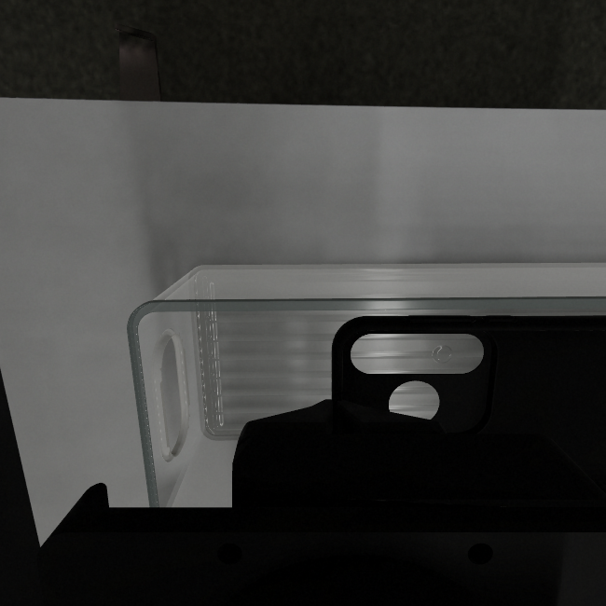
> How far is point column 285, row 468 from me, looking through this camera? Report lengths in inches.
3.5 in
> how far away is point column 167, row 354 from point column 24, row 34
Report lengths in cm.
79.6 cm
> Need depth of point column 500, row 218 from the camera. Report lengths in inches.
8.0 in
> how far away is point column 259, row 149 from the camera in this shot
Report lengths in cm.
19.5 cm
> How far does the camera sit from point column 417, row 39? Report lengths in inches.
28.6 in
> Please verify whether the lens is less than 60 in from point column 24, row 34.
yep
